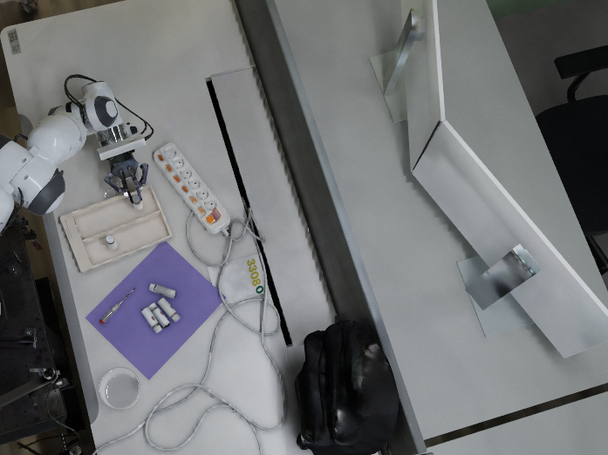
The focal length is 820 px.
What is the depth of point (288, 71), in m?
2.195
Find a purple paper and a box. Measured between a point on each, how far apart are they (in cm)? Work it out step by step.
Purple paper: at (157, 353), depth ≈ 233.5 cm
Box: at (113, 221), depth ≈ 243.9 cm
Offset across the image ≈ 40.2 cm
Depth offset = 243.9 − 233.5 = 10.4 cm
Straight-line distance = √(offset across the image² + depth offset²) = √(40.2² + 10.4²) = 41.5 cm
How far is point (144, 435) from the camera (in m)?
2.268
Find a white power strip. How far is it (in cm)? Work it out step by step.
Location: (178, 173)
Opposite edges: (160, 148), (228, 235)
Size in pixels = √((228 − 160)² + (235 − 148)²) = 110 px
Physical size ≈ 33.7 cm
Depth = focal length × physical size ÷ size in pixels = 820 × 33.7 ÷ 110 = 251.2 cm
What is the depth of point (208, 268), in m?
2.411
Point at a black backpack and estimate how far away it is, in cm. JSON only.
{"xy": [338, 402], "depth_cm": 191.4}
